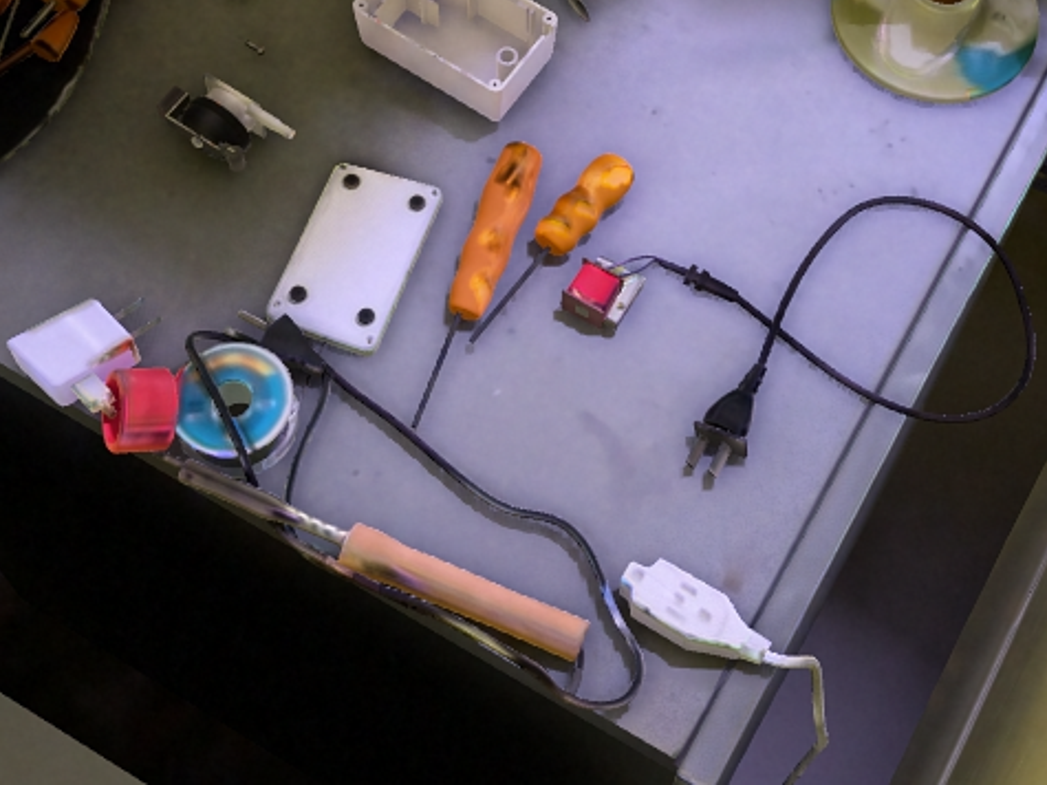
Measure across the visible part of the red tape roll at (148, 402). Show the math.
Real size: about 3.8 cm
Edge pixels: (138, 368), (138, 452)
Apparent size = 452 - 368 = 84 px
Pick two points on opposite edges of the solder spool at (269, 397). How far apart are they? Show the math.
Real size: about 5.4 cm
Edge pixels: (244, 342), (291, 445)
Apparent size = sqrt((291 - 244)^2 + (445 - 342)^2) = 113 px
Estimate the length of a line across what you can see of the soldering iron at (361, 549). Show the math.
Real size: about 19.6 cm
Edge pixels: (180, 471), (581, 644)
Apparent size = sqrt((581 - 180)^2 + (644 - 471)^2) = 437 px
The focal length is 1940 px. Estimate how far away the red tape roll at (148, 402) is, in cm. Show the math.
Depth = focal length * real size / apparent size = 1940 * 3.8 / 84 = 87.8 cm
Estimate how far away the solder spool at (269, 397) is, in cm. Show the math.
Depth = focal length * real size / apparent size = 1940 * 5.4 / 113 = 92.7 cm
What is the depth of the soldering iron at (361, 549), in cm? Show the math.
Depth = focal length * real size / apparent size = 1940 * 19.6 / 437 = 87.0 cm
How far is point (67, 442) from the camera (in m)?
1.042
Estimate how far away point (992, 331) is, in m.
1.876
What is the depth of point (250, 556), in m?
1.031
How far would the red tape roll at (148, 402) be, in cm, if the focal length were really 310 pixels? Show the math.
Depth = focal length * real size / apparent size = 310 * 3.8 / 84 = 14.0 cm
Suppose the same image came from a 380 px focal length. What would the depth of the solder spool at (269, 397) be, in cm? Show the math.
Depth = focal length * real size / apparent size = 380 * 5.4 / 113 = 18.2 cm
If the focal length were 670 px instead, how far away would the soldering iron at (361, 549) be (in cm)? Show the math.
Depth = focal length * real size / apparent size = 670 * 19.6 / 437 = 30.1 cm
